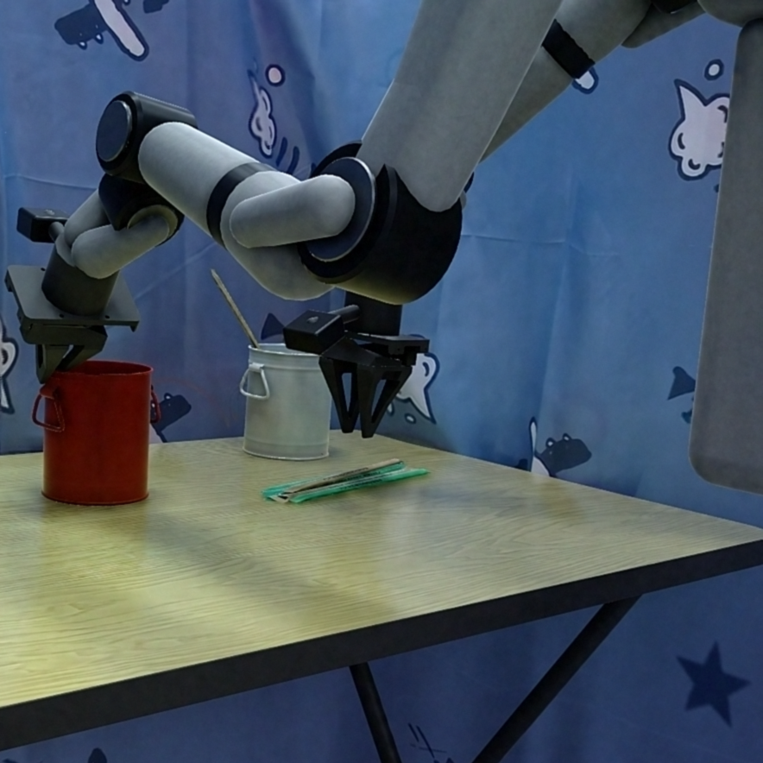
Query: In this image, is the red metal container narrower than 2 inches? Reply YES or NO.
Result: NO.
Query: what is distance of the red metal container to the camera
No need to be exact.
Result: 45 inches.
